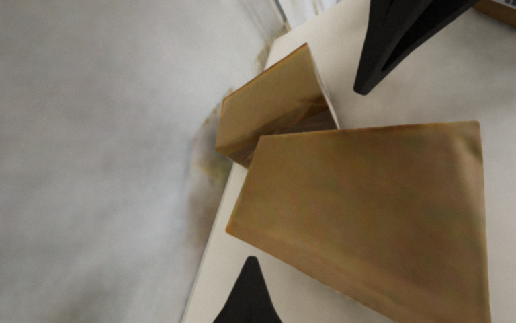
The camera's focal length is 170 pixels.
Input: How far to the left or right of where the gripper is pointing is point (345,133)?
Output: Should be 6.6cm to the right.
Input: pointing at point (289,296): required horizontal and vertical move
Output: Move the gripper 3.6cm to the right and 10.5cm down.
Input: Quick check: fingertips to point (345,133), along the approach axis, how far?
Output: That'd be 5.5cm.
Input: aim check on point (295,114), tolerance 3.5cm
Return a boolean.
Output: false
